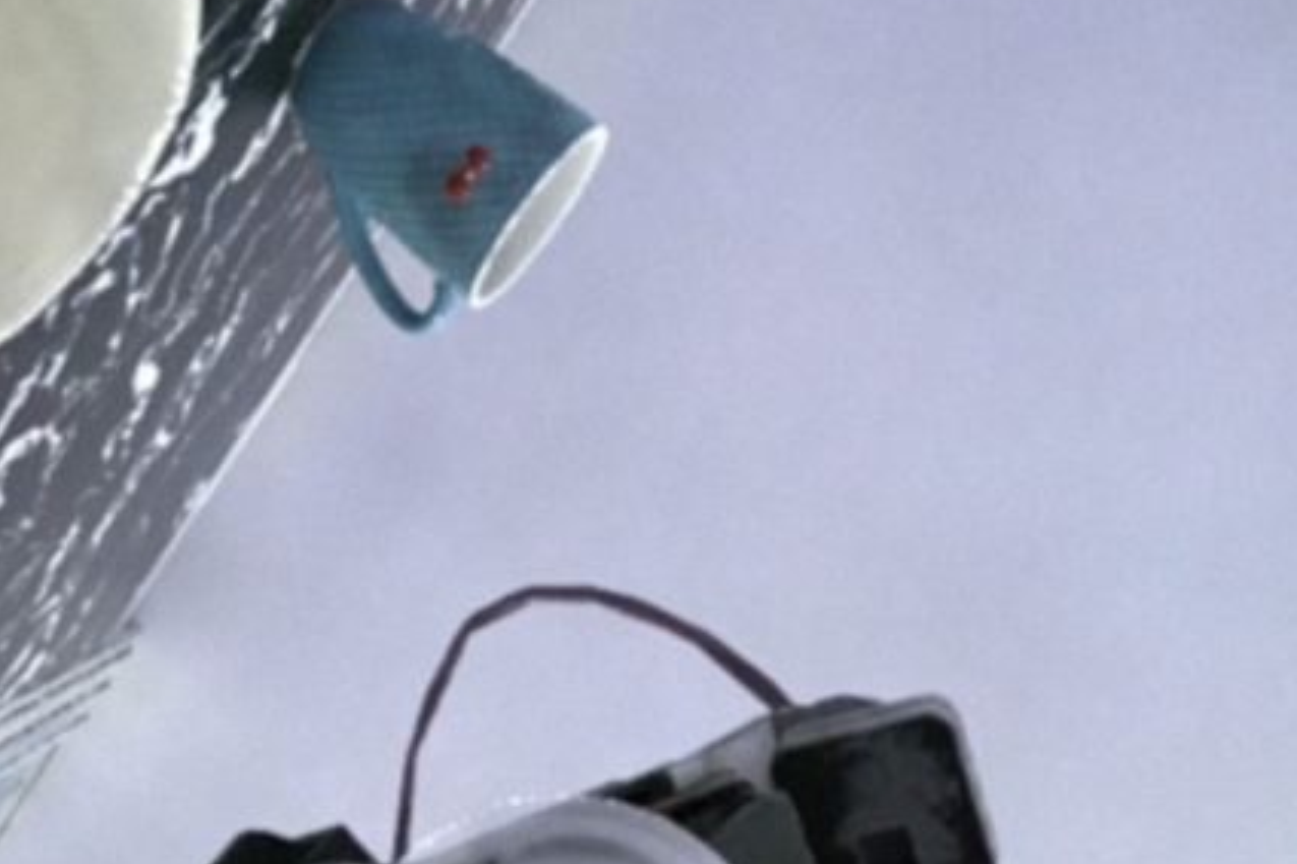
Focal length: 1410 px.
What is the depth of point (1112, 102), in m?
0.73
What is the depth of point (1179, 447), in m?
0.76
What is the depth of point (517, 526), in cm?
85.6
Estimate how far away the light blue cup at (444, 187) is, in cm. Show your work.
True span ≈ 11.8 cm
Opposite edges: (290, 84), (538, 250)
Apparent span = √((538 - 290)² + (250 - 84)²) = 298 px
Depth = focal length × true span / apparent span = 1410 × 11.8 / 298 = 55.8 cm
